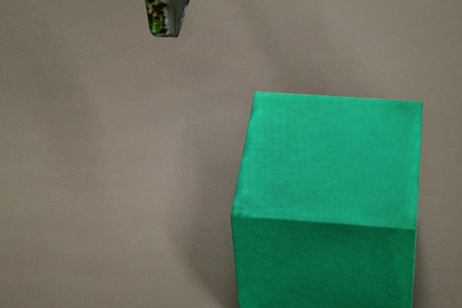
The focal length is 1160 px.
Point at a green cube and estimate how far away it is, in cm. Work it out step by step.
Position in the image: (336, 193)
Endpoints: (232, 206), (417, 216)
Span in pixels = √((417 - 232)² + (216 - 206)²) = 185 px
Physical span ≈ 4.8 cm
Depth = focal length · physical span / span in pixels = 1160 · 4.8 / 185 = 30.1 cm
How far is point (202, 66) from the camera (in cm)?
42.7
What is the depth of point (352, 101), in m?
0.33
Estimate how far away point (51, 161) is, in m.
0.40
